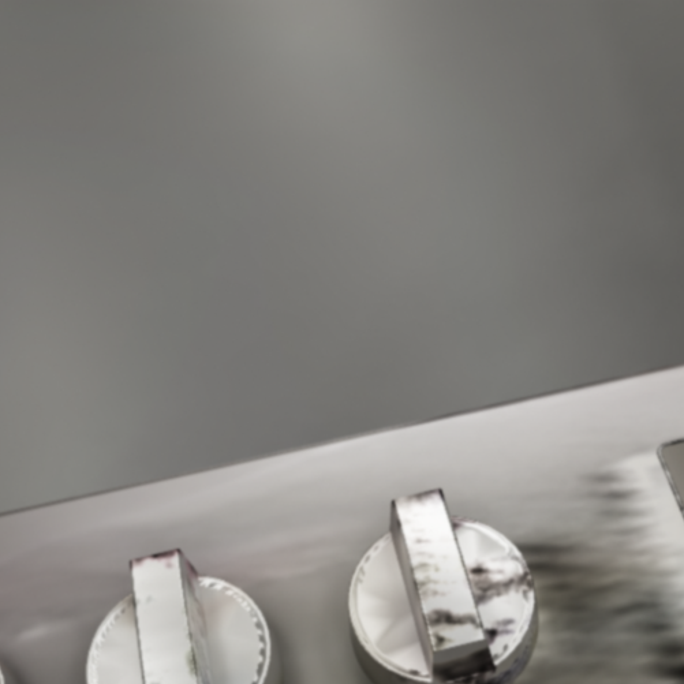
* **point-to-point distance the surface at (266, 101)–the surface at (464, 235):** 29 centimetres
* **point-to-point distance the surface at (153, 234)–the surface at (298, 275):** 17 centimetres
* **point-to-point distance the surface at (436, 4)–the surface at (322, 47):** 15 centimetres
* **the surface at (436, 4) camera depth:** 156 centimetres
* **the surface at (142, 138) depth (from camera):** 151 centimetres
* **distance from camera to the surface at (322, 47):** 154 centimetres
